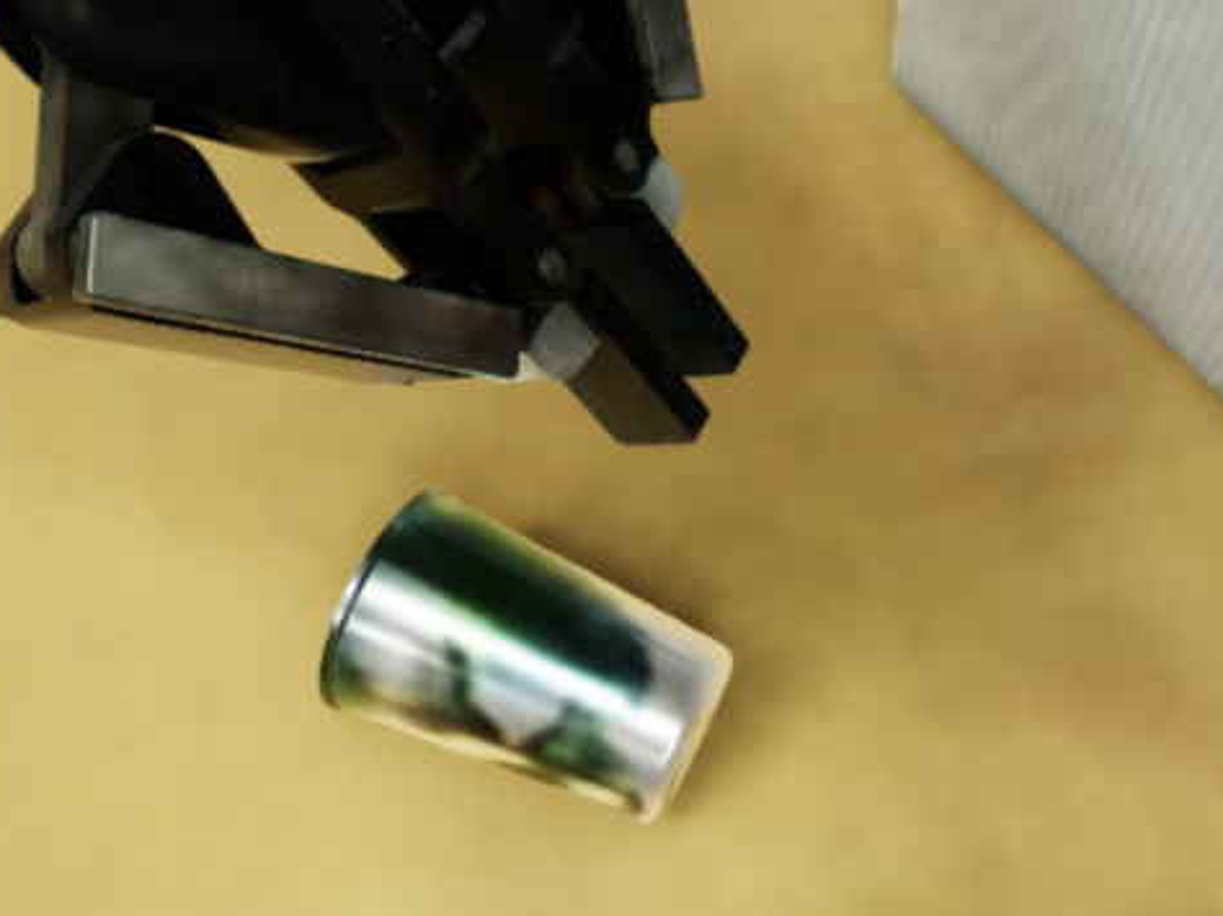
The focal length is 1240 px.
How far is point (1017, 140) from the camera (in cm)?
44.3
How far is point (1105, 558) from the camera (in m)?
0.398
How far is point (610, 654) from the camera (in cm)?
31.1
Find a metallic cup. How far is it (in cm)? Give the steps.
Location: (514, 679)
Edges: (351, 580), (696, 752)
Apparent size = sqrt((696 - 351)^2 + (752 - 580)^2) = 385 px
True size: about 9.5 cm
Distance from the camera = focal length * true size / apparent size = 1240 * 9.5 / 385 = 30.6 cm
